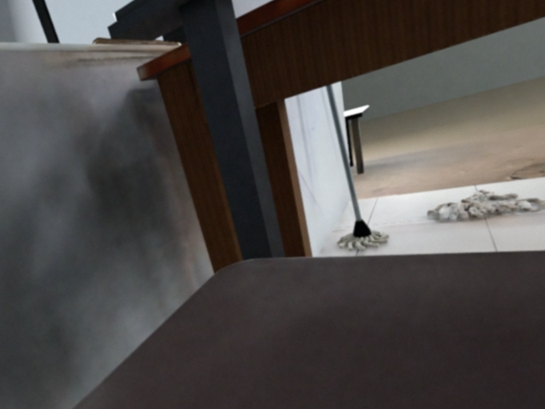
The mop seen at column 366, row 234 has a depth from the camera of 147.4 centimetres.
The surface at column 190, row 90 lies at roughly 55.7 centimetres from the camera.
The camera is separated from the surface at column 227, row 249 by 62.5 centimetres.
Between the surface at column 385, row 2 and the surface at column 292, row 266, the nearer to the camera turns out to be the surface at column 292, row 266.
